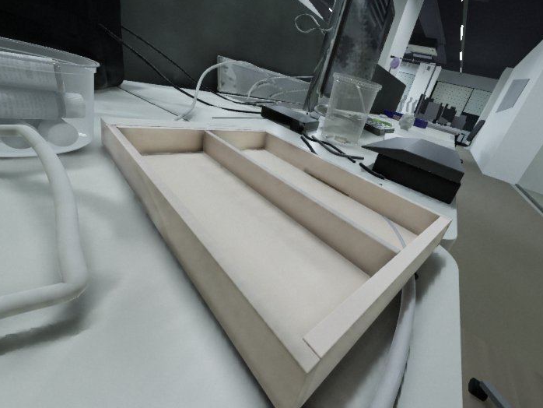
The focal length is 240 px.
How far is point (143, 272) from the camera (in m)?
0.12
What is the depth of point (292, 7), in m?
0.96
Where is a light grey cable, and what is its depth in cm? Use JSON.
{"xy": [394, 358], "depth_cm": 10.4}
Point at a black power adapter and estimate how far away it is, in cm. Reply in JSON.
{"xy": [285, 114], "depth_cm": 55.8}
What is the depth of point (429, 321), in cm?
13.9
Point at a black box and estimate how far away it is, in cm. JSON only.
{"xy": [443, 191], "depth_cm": 34.6}
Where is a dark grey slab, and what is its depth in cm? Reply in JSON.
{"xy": [414, 154], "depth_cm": 35.0}
